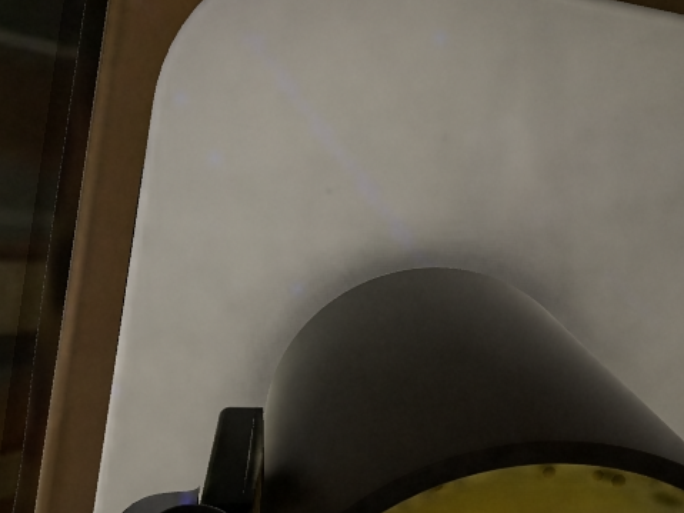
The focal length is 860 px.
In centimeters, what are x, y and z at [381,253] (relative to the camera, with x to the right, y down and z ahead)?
(1.1, -0.1, 23.2)

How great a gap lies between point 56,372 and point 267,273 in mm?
90

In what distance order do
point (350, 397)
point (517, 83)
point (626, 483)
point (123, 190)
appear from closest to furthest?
point (626, 483), point (350, 397), point (517, 83), point (123, 190)

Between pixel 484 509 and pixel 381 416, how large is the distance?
0.021m

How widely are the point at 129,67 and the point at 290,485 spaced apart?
0.160 meters

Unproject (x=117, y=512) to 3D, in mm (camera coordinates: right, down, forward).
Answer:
(-64, 73, 244)

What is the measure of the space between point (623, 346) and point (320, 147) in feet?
0.329

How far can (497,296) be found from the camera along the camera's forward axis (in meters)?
0.188

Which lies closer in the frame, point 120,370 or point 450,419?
point 450,419

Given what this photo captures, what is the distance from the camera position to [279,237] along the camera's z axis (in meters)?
0.230

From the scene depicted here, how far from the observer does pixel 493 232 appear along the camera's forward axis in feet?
0.760

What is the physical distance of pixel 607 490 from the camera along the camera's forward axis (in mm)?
123

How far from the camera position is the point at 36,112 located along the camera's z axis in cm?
28.4

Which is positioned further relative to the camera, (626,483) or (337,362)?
(337,362)

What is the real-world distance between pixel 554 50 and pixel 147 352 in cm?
13.4

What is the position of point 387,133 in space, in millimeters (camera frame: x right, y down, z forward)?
(12, -32, 225)

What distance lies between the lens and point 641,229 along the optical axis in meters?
0.233

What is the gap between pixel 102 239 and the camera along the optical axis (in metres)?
0.265

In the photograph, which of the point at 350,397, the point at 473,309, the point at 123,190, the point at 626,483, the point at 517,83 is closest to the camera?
the point at 626,483

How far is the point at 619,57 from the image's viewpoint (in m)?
0.224

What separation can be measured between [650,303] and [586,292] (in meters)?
0.018

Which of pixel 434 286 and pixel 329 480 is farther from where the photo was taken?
pixel 434 286

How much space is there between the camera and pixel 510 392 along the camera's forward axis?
0.429ft
